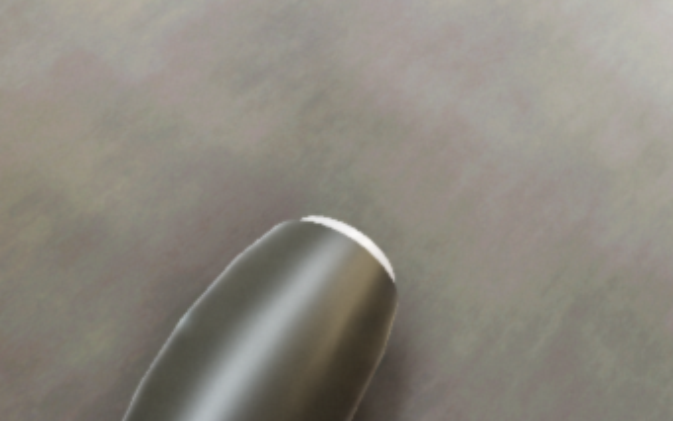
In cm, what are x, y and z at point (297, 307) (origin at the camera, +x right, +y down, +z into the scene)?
(-0.4, 1.1, 12.6)

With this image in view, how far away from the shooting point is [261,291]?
12.7 centimetres

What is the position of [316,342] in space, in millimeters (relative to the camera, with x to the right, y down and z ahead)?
(-2, 15, 125)

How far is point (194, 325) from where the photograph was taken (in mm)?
127

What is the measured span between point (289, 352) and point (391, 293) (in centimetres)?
1.9

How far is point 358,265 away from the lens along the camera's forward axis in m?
0.133

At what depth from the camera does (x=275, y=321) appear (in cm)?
12.4

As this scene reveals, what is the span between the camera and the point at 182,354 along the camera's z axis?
4.87 inches

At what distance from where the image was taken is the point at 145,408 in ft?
0.399

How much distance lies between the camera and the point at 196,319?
128 millimetres

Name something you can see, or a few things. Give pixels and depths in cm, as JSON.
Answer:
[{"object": "black rounded cap", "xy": [233, 386], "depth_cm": 12.0}]

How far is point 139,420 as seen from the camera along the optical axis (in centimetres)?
12.1
